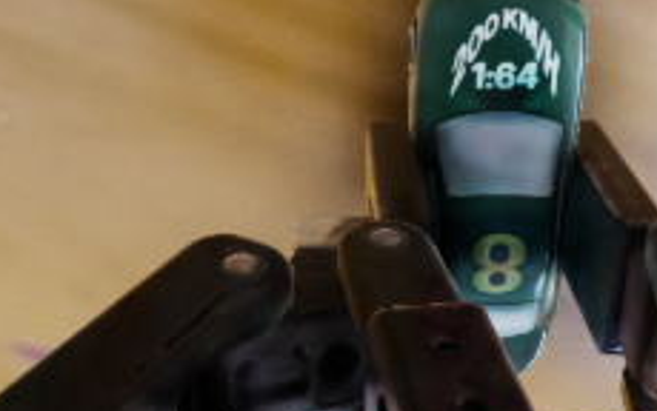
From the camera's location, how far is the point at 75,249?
0.181m

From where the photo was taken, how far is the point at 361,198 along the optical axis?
17.8 centimetres

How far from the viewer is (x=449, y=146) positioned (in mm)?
152

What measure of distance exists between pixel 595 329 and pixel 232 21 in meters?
0.075

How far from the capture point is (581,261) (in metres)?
0.151

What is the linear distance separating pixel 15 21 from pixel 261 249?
0.229 feet

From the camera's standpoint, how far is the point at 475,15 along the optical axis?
0.144 m

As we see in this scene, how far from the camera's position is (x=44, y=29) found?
6.38 inches

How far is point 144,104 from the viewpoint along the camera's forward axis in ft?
0.554

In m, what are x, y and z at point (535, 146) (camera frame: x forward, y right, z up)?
(0.152, 0.031, 0.009)

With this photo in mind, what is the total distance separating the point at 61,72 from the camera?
0.544 feet

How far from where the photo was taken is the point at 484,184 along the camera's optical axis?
15.1cm

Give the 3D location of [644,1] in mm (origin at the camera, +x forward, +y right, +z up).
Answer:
(163, 52, 34)

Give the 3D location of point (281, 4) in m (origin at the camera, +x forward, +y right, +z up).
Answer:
(0.161, -0.008, 0.033)
